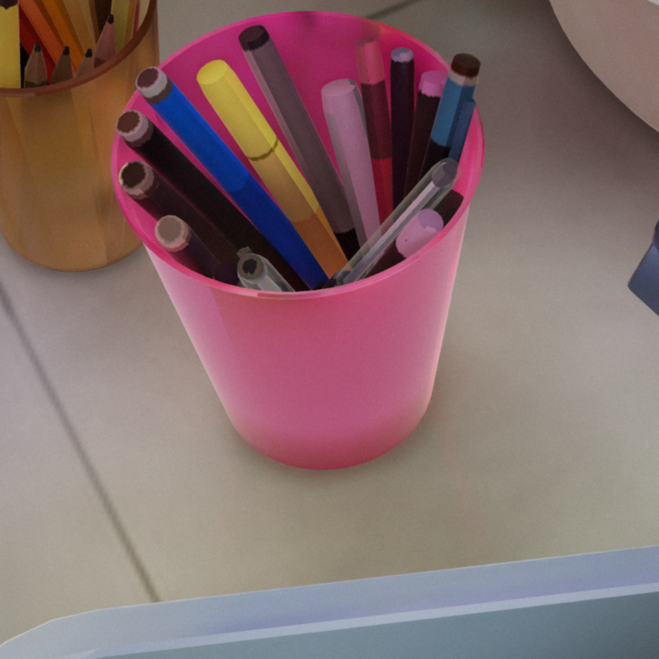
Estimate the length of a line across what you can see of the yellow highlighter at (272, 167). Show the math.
Physical size ≈ 1.2 cm
Opposite edges: (260, 176), (290, 156)
Size in the image = √((290 - 260)² + (176 - 156)²) = 36 px
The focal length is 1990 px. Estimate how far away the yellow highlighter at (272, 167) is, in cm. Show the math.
Distance = focal length · physical size / size in the image = 1990 · 1.2 / 36 = 66.3 cm
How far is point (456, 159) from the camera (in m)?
0.633
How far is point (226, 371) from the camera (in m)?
0.656
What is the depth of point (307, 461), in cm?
70.2
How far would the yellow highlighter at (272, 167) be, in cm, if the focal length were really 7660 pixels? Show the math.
Distance = focal length · physical size / size in the image = 7660 · 1.2 / 36 = 255.3 cm
